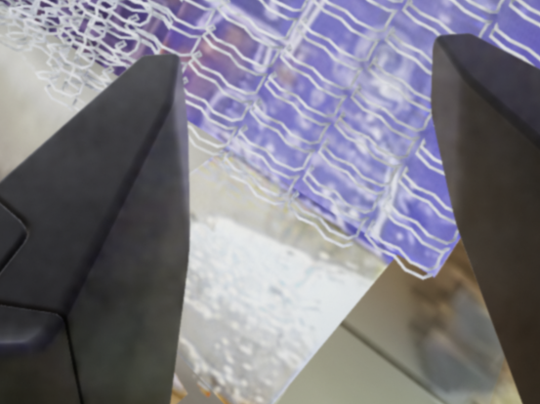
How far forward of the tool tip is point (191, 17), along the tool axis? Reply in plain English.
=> Looks like 14.0 cm.
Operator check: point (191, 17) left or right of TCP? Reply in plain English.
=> My answer: left.
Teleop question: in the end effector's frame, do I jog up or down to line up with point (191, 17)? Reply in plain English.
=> Move the gripper down.
